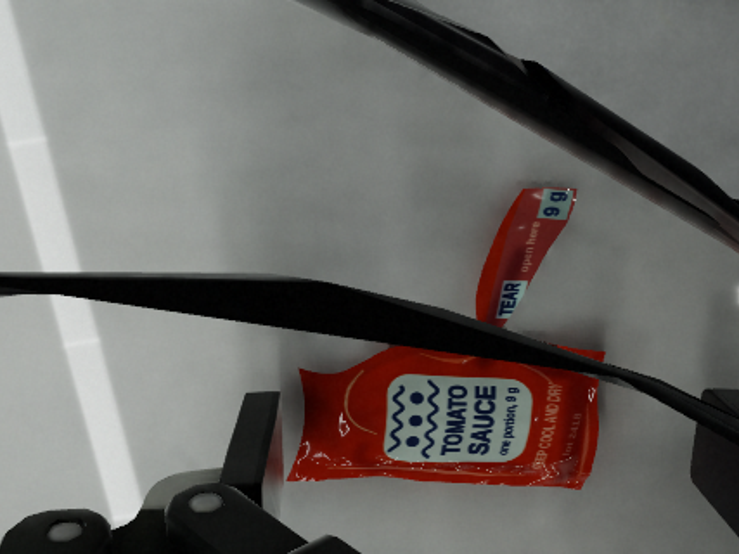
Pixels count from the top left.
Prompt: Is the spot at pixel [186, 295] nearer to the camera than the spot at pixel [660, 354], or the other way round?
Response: The spot at pixel [186, 295].

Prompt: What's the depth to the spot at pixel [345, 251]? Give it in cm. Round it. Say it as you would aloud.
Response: Sixteen centimetres.

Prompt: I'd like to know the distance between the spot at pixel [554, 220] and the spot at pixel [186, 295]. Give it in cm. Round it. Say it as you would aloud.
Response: Twelve centimetres.

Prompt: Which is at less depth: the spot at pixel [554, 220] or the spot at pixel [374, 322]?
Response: The spot at pixel [374, 322].

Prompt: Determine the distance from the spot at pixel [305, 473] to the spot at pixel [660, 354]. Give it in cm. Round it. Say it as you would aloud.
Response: Eight centimetres.

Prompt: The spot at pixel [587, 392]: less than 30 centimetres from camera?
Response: Yes.

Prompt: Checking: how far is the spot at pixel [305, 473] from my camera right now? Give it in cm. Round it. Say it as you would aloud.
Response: Seventeen centimetres.

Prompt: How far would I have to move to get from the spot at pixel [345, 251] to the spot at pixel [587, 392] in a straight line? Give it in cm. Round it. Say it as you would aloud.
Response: Six centimetres.

